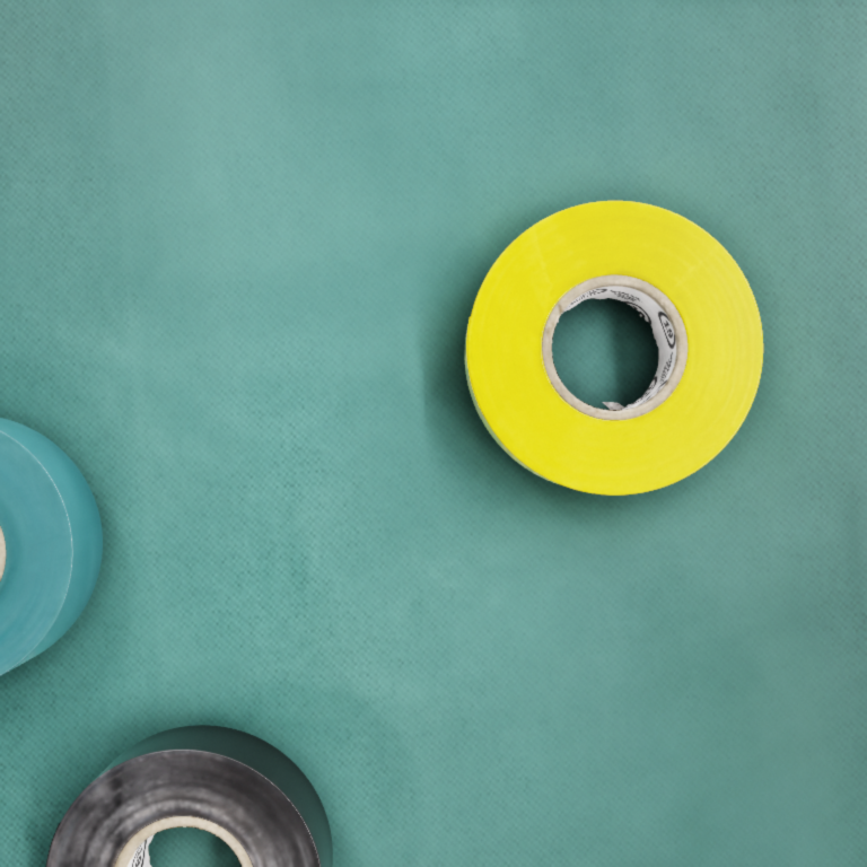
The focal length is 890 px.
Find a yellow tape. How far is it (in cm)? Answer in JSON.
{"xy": [533, 271], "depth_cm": 22.6}
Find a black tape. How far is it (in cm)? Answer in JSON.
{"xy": [255, 782], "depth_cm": 22.6}
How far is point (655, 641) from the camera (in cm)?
24.5
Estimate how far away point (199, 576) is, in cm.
24.6
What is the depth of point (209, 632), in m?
0.25
